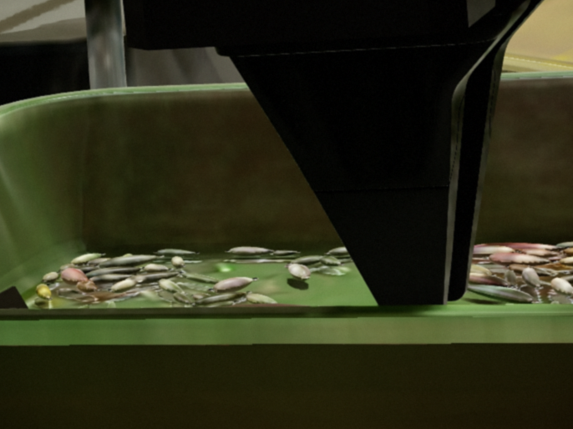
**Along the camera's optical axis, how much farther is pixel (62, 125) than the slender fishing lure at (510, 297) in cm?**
9.8

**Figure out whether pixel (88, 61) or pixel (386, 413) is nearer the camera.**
pixel (386, 413)

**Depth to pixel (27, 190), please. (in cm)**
72.0

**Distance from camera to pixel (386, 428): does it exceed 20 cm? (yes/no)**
Yes.

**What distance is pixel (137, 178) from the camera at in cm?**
73.7

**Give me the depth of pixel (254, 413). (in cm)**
46.7

